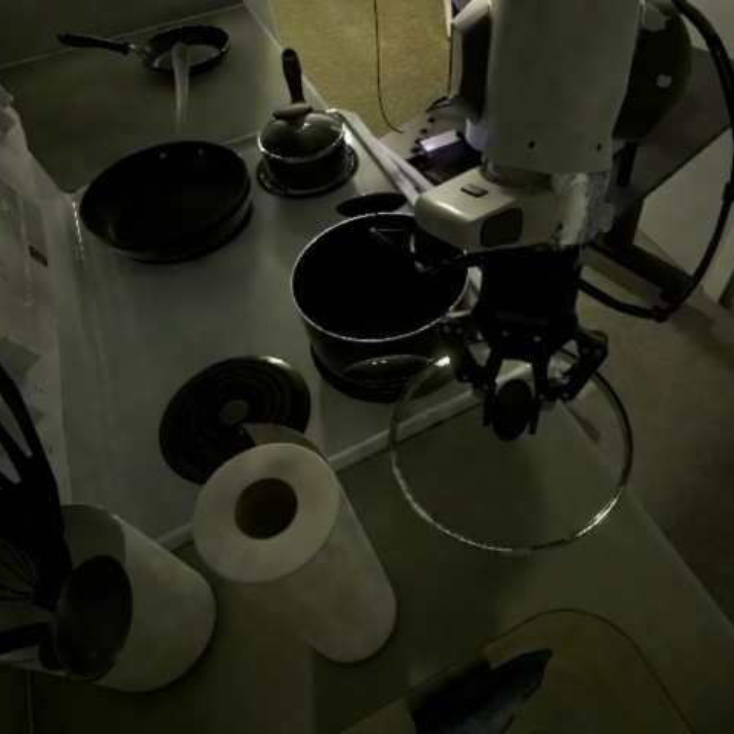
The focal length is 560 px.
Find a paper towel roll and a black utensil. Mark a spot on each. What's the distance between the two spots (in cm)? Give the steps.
Paper towel roll: at (328, 568), depth ≈ 35.1 cm
Black utensil: at (95, 617), depth ≈ 34.5 cm
Difference in the image plane ≈ 14.4 cm
Depth difference = 35.1 - 34.5 = 0.6 cm
Straight-line distance = √(difference in the image plane² + depth difference²) = √(14.4² + 0.6²) = 14.4 cm
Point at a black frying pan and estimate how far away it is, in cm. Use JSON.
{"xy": [156, 48], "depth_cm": 130.0}
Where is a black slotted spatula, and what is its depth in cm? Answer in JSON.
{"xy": [45, 532], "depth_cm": 42.5}
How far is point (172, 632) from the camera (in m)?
0.50
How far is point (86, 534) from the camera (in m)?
0.51
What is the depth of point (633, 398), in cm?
178.4
